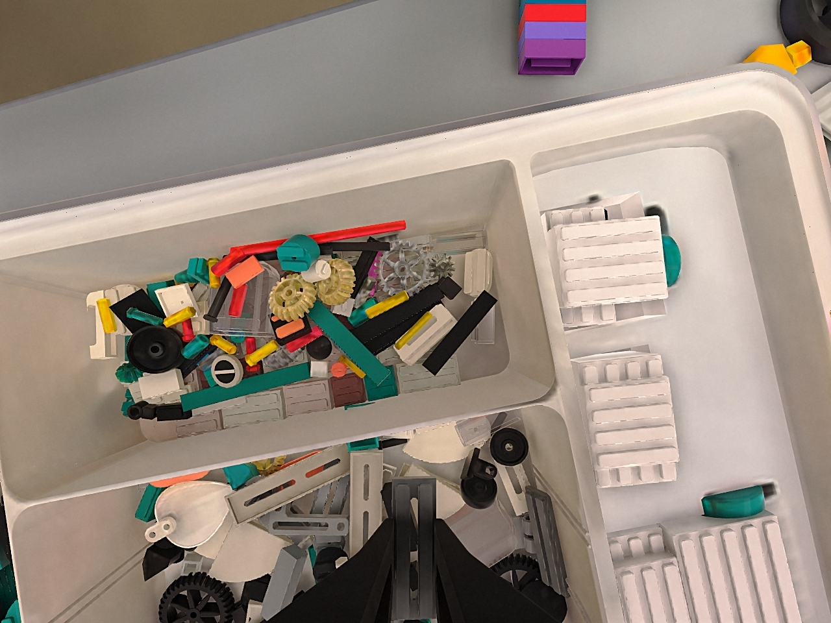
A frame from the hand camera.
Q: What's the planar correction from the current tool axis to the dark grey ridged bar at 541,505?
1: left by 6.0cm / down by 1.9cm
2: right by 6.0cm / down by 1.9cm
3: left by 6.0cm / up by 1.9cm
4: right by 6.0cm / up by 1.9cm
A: 2
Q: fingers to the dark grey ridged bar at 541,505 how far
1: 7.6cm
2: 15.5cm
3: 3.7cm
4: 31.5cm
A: 1
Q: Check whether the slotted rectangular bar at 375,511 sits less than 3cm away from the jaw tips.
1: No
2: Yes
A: 1
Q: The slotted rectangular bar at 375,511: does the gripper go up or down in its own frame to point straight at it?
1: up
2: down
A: 2
